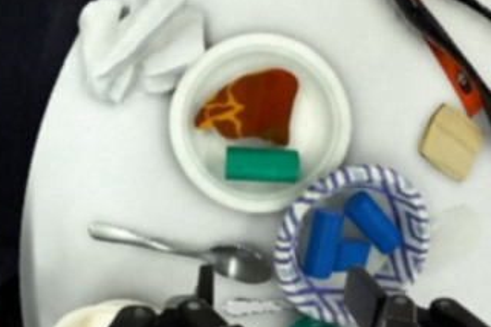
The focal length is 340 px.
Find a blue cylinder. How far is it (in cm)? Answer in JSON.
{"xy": [332, 219], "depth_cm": 28.1}
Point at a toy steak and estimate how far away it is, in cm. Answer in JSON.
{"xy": [268, 106], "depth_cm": 27.2}
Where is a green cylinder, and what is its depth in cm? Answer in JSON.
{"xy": [285, 161], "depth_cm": 27.0}
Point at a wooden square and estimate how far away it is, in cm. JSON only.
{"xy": [456, 158], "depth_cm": 28.8}
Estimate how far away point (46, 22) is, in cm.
91.9
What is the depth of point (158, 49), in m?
0.257
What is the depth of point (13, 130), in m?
1.021
